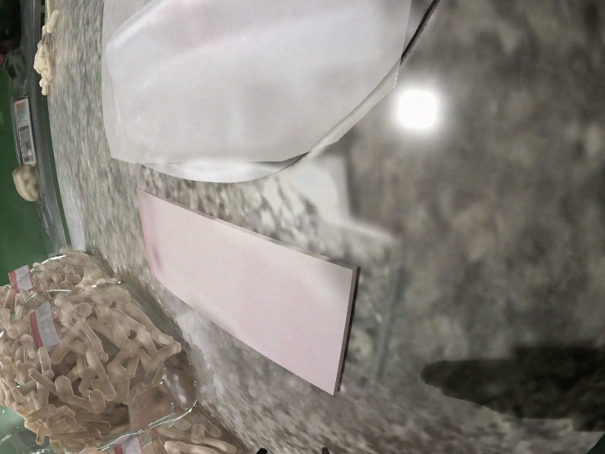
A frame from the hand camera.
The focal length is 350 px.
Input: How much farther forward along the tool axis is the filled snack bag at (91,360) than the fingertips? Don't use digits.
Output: Eighteen centimetres.
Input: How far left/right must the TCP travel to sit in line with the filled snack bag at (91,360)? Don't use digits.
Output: Left twenty centimetres.
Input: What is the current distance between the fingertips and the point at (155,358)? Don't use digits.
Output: Twenty-seven centimetres.
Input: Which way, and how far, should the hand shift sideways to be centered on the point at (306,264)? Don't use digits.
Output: Right one centimetre.
